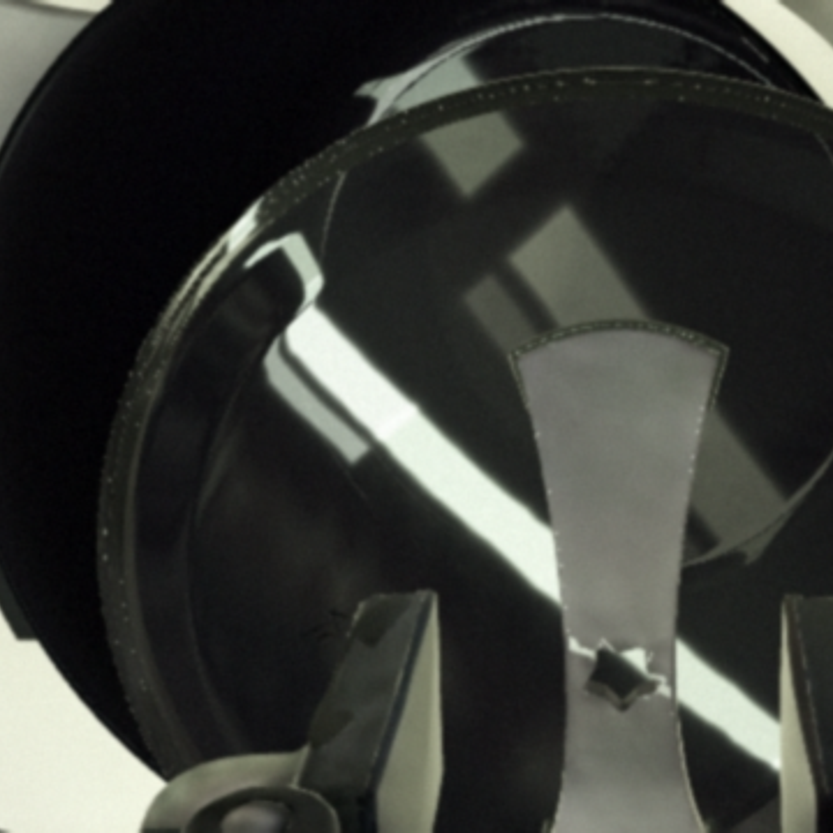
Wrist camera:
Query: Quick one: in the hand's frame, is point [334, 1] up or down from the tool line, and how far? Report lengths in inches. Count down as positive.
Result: -2.3
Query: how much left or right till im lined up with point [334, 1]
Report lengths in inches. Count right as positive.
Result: -1.5
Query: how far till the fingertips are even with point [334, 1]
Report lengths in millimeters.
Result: 81
